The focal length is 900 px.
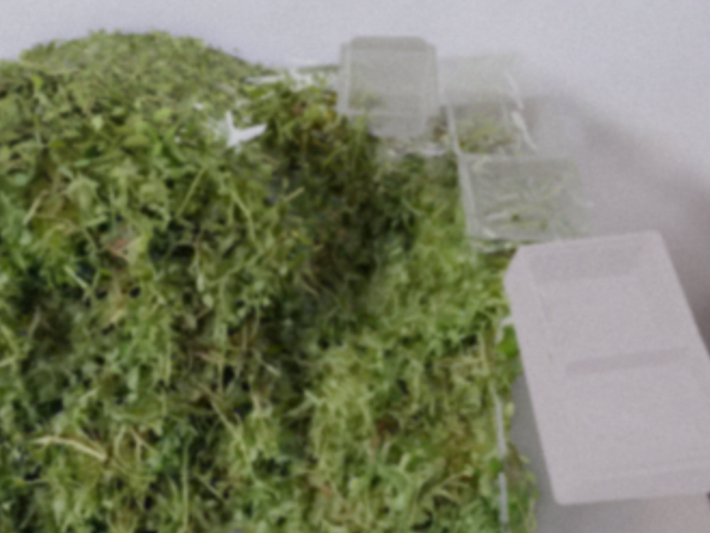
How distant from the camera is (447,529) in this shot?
2.380ft

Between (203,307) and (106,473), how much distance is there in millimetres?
156

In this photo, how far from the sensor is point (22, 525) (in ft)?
2.290

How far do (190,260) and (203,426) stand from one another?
142 millimetres

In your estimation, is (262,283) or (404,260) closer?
(262,283)

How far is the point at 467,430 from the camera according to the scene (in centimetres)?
79.9

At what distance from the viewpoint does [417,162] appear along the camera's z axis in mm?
1028

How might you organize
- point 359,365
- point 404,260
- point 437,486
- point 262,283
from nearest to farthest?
point 437,486 → point 262,283 → point 359,365 → point 404,260

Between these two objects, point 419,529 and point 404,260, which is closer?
point 419,529

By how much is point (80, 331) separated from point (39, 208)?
0.347 feet

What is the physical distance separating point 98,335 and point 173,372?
69 mm

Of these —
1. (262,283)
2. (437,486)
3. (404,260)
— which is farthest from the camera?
(404,260)

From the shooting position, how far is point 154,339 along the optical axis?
711 millimetres

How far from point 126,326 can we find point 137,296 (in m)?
0.034

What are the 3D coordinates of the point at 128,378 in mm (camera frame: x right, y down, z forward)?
(-186, 92, 732)

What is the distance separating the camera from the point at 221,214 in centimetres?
77.6

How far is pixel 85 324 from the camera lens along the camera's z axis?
2.425 feet

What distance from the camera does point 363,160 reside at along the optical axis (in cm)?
96.0

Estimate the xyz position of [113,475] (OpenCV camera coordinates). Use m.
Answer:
(-0.195, 0.168, 0.714)

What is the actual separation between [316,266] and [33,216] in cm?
26.1

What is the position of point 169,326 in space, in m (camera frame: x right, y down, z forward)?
(-0.149, 0.049, 0.718)

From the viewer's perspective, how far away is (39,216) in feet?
2.413
